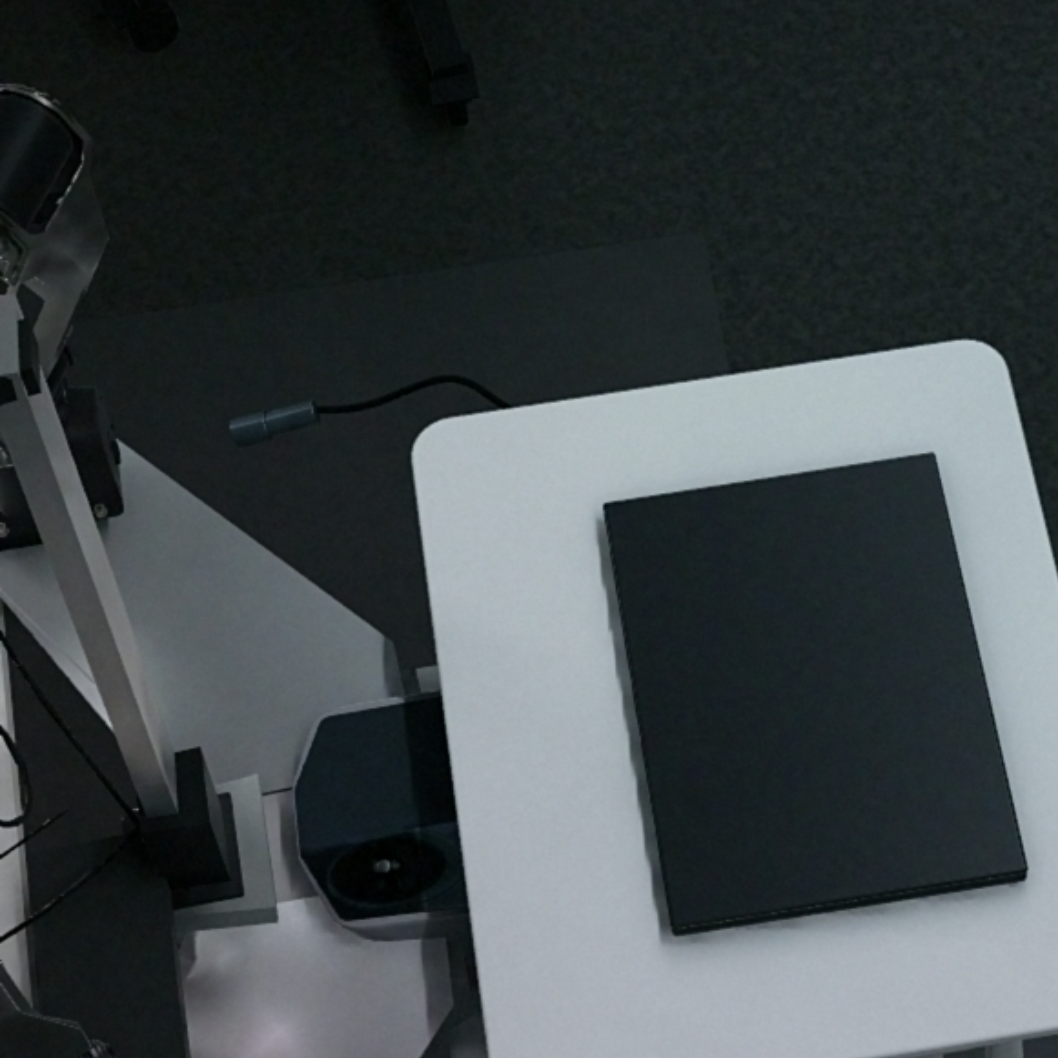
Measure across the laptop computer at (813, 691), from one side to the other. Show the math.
Physical size ≈ 22.9 cm
Edge pixels: (637, 720), (982, 664)
Apparent size = √((982 − 637)² + (720 − 664)²) = 350 px
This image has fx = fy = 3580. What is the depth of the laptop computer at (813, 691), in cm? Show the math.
Depth = focal length × physical size / apparent size = 3580 × 22.9 / 350 = 234.2 cm
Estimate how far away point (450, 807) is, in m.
2.40
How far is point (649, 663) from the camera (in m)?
2.36
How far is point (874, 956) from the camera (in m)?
2.26
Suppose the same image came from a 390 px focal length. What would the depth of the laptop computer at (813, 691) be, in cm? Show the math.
Depth = focal length × physical size / apparent size = 390 × 22.9 / 350 = 25.5 cm
